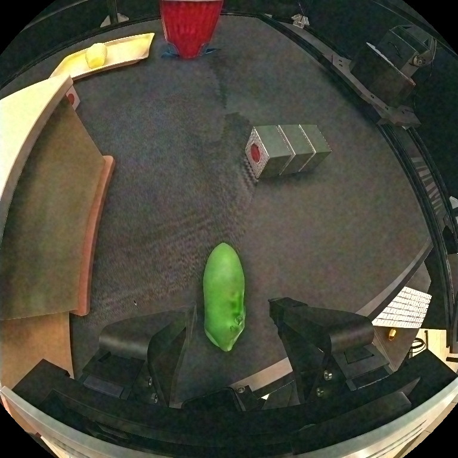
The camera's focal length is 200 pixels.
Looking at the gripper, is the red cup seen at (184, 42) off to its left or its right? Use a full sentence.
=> To line up with the red cup seen at (184, 42), the gripper must shift left.
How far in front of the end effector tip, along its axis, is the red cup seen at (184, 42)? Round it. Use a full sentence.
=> The forward offset of the red cup seen at (184, 42) from the gripper's fingertips along the gripper's pointing direction is 10 centimeters.
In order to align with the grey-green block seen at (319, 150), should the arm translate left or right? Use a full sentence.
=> Compared with the jaws, the grey-green block seen at (319, 150) is off to the right.
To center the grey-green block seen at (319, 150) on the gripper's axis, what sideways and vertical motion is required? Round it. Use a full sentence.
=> Aligning the claw with the grey-green block seen at (319, 150) in the gripper frame takes 8 centimeters right and 12 centimeters up.
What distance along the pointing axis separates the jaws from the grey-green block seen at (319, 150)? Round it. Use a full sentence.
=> To be level with the grey-green block seen at (319, 150), the gripper must still advance 4 centimeters.
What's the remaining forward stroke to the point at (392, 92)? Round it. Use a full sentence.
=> Counting only the direction the gripper points, the point at (392, 92) is ahead of the jaw tips by 11 centimeters.
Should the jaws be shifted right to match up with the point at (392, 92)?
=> Yes
